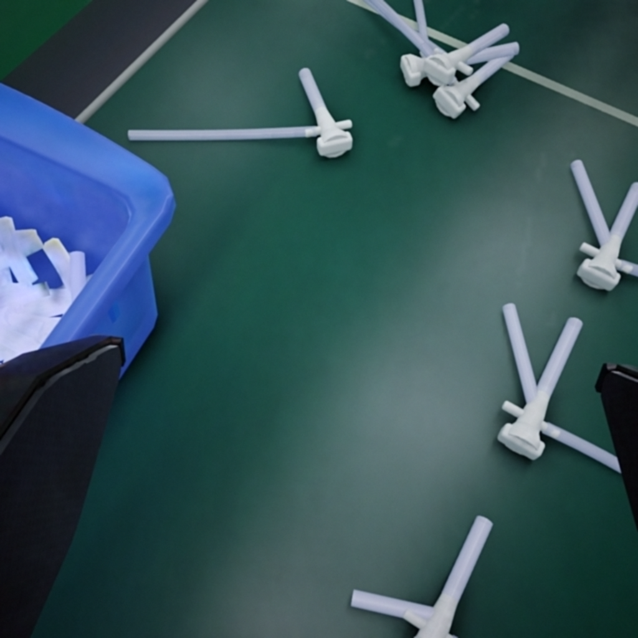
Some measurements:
### Quick one: depth of the surface at x=286, y=96?
Roughly 10.1 inches.

### How far is the surface at x=257, y=180 to the surface at x=390, y=125?
Roughly 2.4 inches.

### Which is the more faraway one, the surface at x=122, y=279 or the surface at x=390, y=125?
The surface at x=390, y=125.

